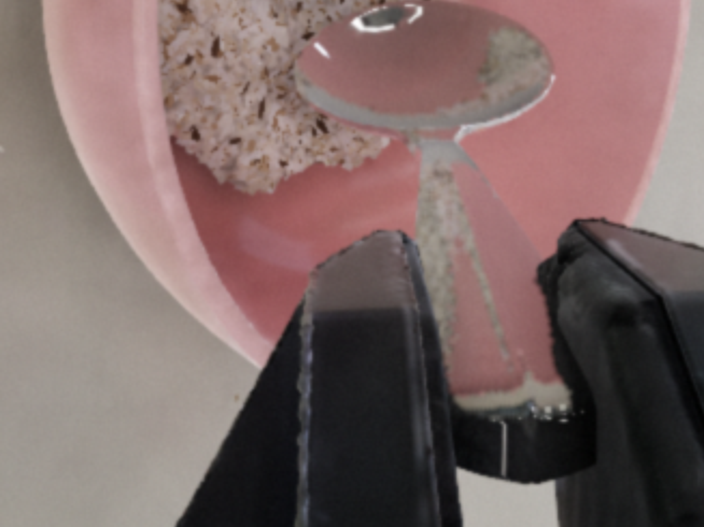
- the silver spoon at (x=377, y=57) z-depth (cm): 23
- pixel (x=702, y=211) z-depth (cm): 40
- pixel (x=240, y=259) z-depth (cm): 23
